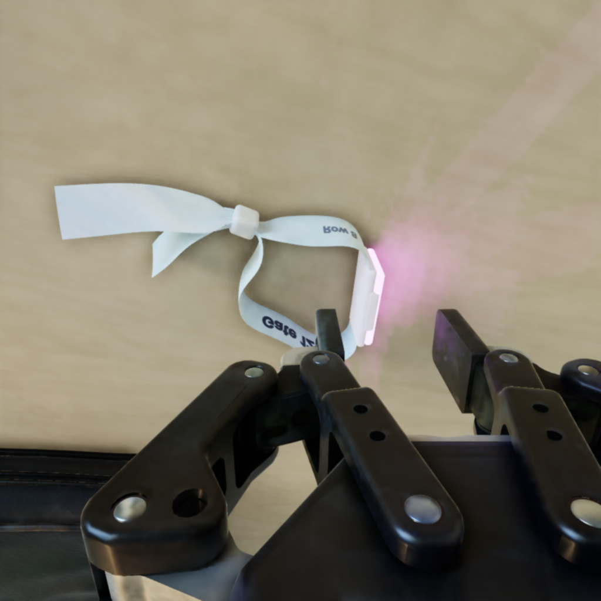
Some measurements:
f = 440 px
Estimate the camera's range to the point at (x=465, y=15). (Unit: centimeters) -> Approx. 14.9cm.
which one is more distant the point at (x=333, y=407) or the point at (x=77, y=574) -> The point at (x=77, y=574).
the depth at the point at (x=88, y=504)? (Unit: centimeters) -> Approx. 7.5cm.
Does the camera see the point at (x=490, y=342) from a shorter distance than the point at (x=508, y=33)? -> No.
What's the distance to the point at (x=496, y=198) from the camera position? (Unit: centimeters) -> Approx. 19.0cm.
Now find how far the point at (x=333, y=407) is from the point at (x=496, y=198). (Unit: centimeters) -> Approx. 14.0cm.
